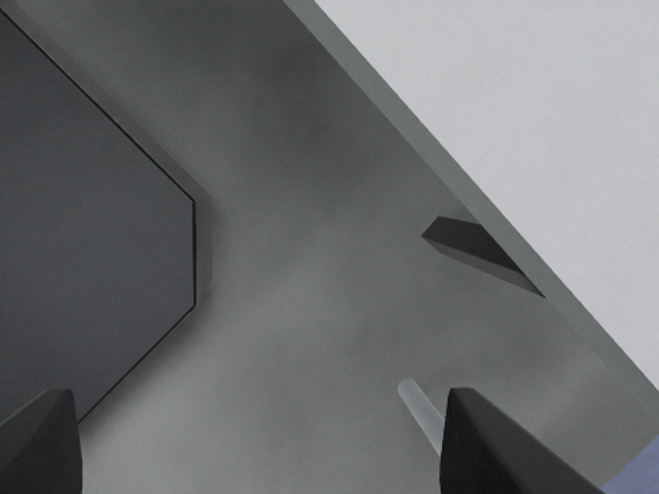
**To center the gripper on the surface at [527, 244], go left or right?**
right

**Give the horizontal offset in the image from the fingertips to the surface at [548, 284]. Answer in centimetres. Leave out the unit. Positive means right.**
9.0

**What depth does the camera see the surface at [548, 284] at? Answer in centimetres. Leave out the unit.**
30.0

**From the fingertips, how far forward (along the gripper axis) is the surface at [416, 117]? Answer in centimetres. Leave out the unit.**
16.9

